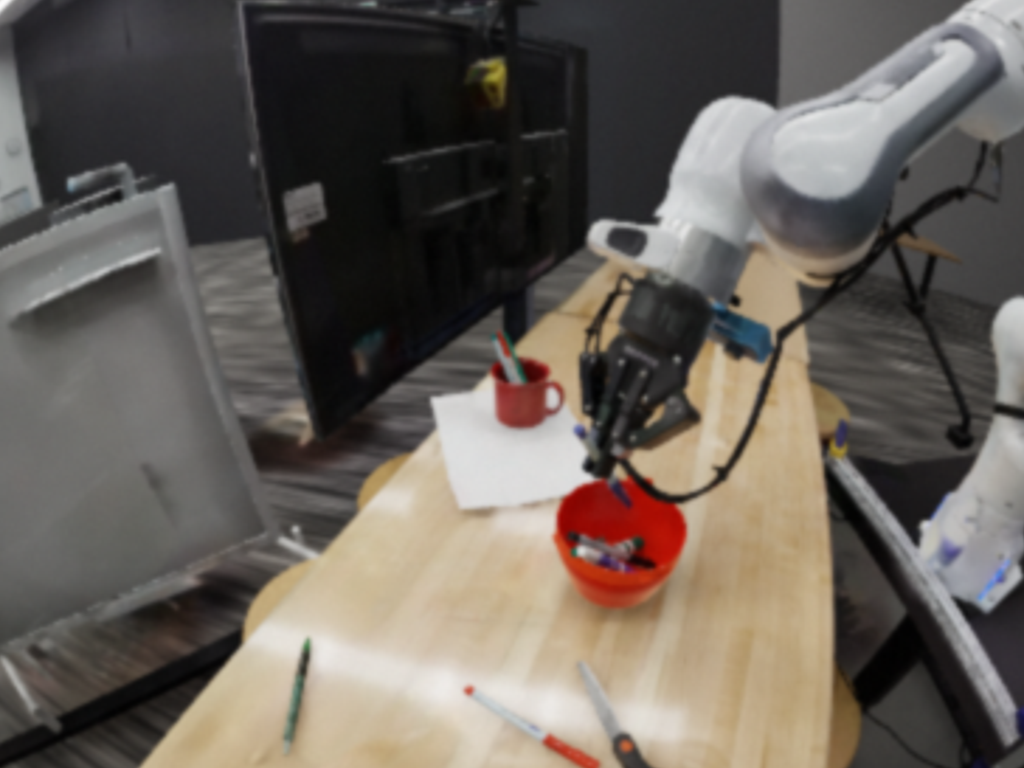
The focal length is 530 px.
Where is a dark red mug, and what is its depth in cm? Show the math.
Position in the image: (530, 398)
Edges: (495, 396), (562, 388)
Apparent size = √((562 − 495)² + (396 − 388)²) = 67 px
Actual size ≈ 9.9 cm
Distance = focal length × actual size ÷ apparent size = 530 × 9.9 ÷ 67 = 78.3 cm
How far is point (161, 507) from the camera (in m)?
1.363
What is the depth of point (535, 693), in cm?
45.7
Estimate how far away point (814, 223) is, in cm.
24.5
